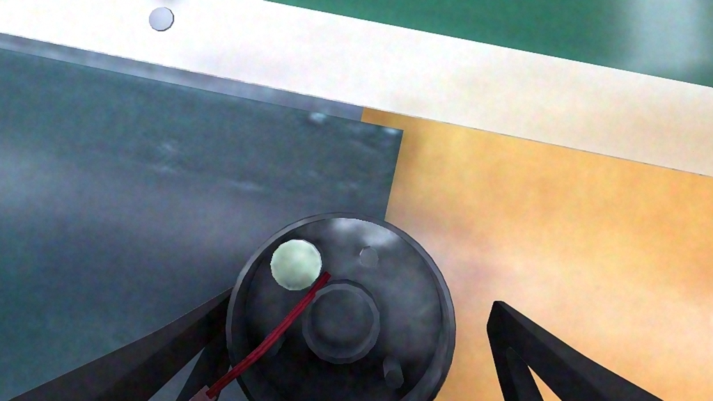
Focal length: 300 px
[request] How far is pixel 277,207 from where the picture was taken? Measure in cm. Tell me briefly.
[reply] Approximately 15.9 centimetres.
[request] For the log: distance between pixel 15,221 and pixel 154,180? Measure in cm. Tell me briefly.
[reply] Straight line: 7.9 centimetres.
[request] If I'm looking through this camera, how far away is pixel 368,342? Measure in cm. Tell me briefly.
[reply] Estimated at 7.8 centimetres.
